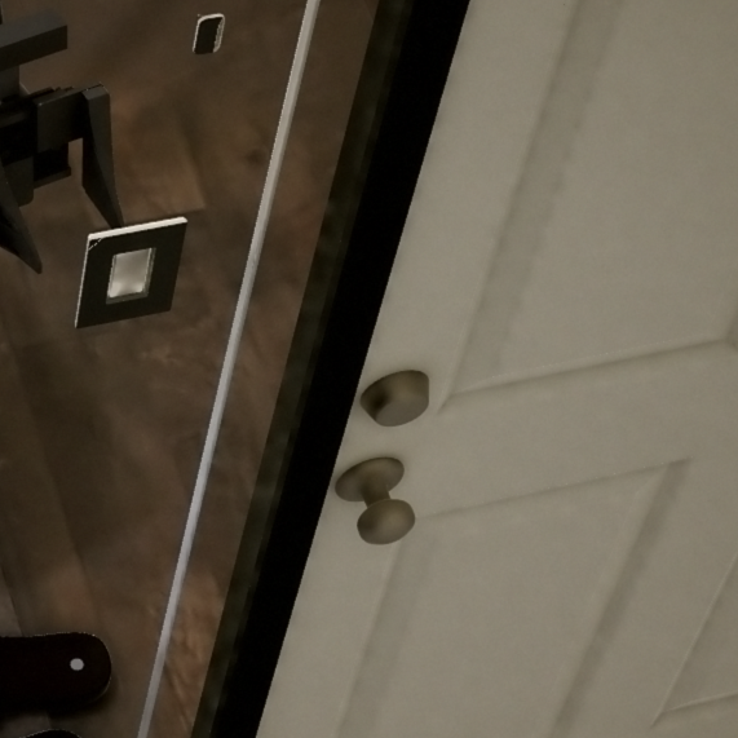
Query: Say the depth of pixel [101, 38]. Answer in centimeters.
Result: 442 cm
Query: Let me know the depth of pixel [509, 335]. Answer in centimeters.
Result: 287 cm
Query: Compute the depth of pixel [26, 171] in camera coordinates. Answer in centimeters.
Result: 274 cm
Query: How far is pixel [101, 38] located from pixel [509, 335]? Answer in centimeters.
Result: 168 cm
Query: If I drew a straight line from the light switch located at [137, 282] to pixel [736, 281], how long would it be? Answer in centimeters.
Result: 55 cm
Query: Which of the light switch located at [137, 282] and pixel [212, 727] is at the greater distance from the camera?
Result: Pixel [212, 727]
